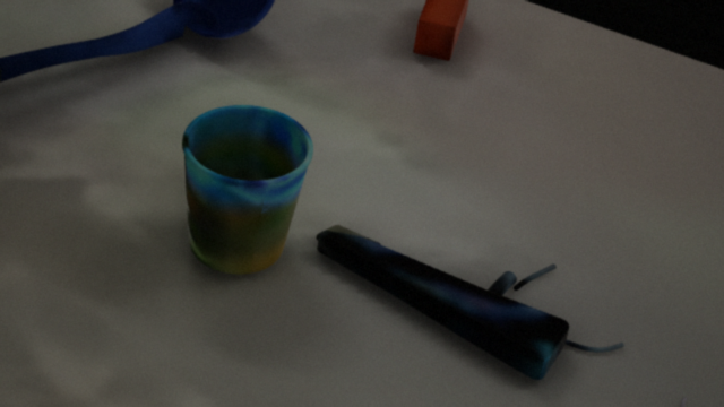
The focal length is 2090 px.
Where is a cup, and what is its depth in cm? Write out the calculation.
Position in the image: (258, 199)
Edge pixels: (247, 105), (247, 273)
Size in pixels = 273 - 105 = 168 px
Physical size: about 9.6 cm
Depth = focal length * physical size / size in pixels = 2090 * 9.6 / 168 = 119.4 cm
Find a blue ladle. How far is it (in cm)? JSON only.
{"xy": [242, 13], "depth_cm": 137.5}
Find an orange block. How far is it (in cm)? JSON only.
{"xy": [432, 28], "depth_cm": 138.0}
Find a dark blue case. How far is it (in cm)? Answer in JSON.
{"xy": [462, 311], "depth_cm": 116.6}
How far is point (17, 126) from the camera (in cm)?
128.0
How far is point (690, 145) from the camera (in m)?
1.351
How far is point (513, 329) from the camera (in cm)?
115.6
